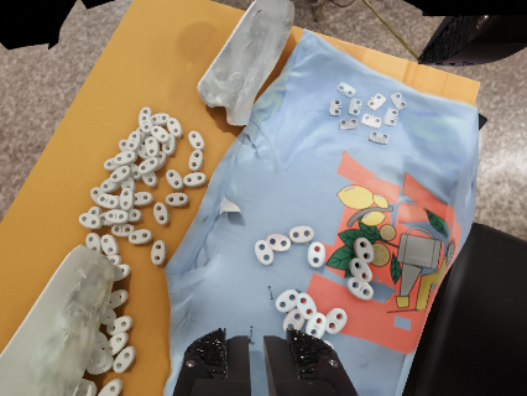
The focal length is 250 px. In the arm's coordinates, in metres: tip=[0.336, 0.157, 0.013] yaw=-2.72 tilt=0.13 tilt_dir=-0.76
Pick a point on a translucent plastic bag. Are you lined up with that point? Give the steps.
Translucent plastic bag: at (227, 78)
Going straight down, the gripper lands at: (255, 326)
Offset right in the picture ≈ -0.024 m
Offset up in the picture ≈ 0.221 m
Picture right, in the arm's axes = (cos(yaw), sin(yaw)) = (cos(-2.72), sin(-2.72)) = (-0.912, -0.409)
Picture up, in the arm's axes = (-sin(yaw), cos(yaw)) = (0.409, -0.912)
Move = offset right · picture right + offset up · picture up = -0.024 · (-0.912, -0.409) + 0.221 · (0.409, -0.912) = (0.112, -0.192) m
Target = tip + move = (0.336, 0.157) + (0.112, -0.192) = (0.448, -0.035) m
Distance to move = √(0.112² + (-0.192)²) = 0.222 m
Lined up (within 0.02 m)? 0.222 ≥ 0.02, so no
